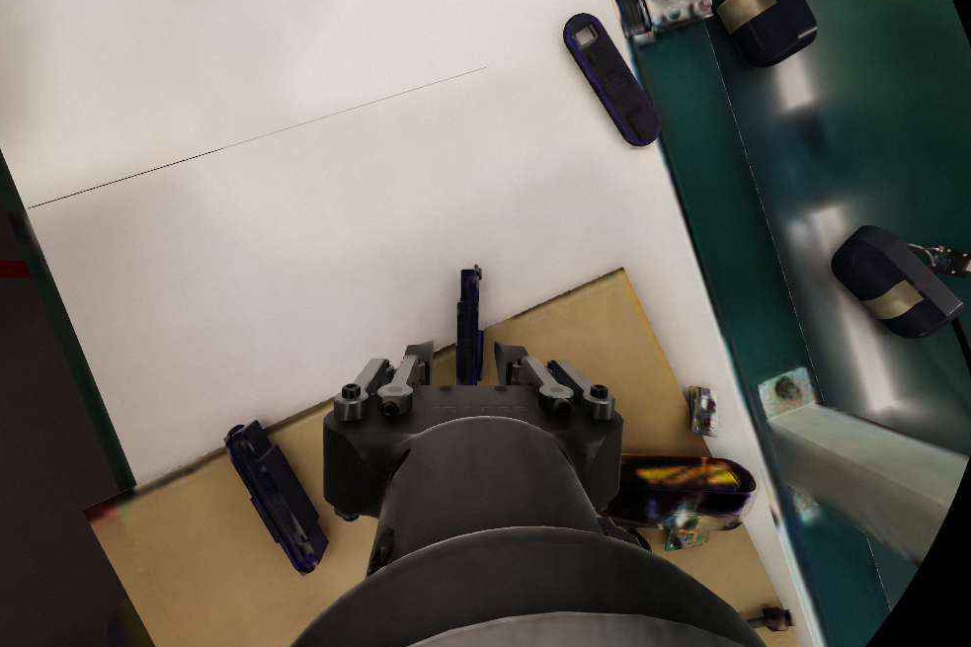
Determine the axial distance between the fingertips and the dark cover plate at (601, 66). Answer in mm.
26 mm

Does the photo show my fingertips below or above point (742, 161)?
below

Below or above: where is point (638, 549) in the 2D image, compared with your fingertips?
below

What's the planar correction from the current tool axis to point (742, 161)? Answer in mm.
right 192 mm, then up 117 mm

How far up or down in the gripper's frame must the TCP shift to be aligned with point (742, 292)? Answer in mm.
up 27 mm

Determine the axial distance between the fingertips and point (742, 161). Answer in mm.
27 mm

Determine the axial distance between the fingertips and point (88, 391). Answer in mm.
13 mm

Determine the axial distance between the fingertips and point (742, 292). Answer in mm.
19 mm

